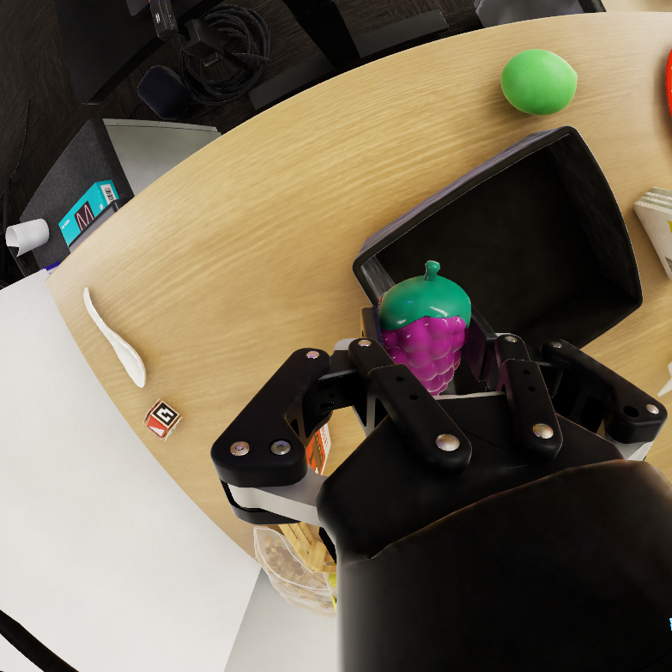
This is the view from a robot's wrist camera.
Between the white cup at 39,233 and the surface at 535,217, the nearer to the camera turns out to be the surface at 535,217.
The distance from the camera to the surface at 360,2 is 67 centimeters.
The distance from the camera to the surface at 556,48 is 16 centimeters.
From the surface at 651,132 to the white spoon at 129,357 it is 58 centimeters.
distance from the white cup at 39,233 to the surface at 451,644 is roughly 88 centimeters
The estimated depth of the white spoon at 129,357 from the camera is 37 centimeters.
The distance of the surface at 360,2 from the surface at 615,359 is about 110 centimeters.
